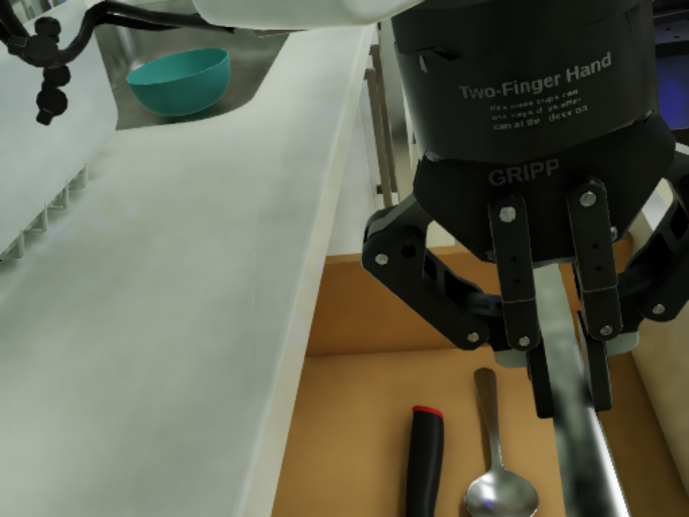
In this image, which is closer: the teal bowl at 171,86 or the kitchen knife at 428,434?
The kitchen knife.
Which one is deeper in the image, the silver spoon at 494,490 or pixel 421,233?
The silver spoon at 494,490.
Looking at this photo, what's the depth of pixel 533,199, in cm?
23.2 cm.
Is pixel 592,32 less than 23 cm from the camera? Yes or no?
Yes.
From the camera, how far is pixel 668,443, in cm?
47.8 cm.
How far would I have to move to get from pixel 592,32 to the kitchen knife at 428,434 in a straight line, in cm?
36.3 cm.
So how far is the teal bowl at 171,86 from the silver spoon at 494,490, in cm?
82.0 cm.
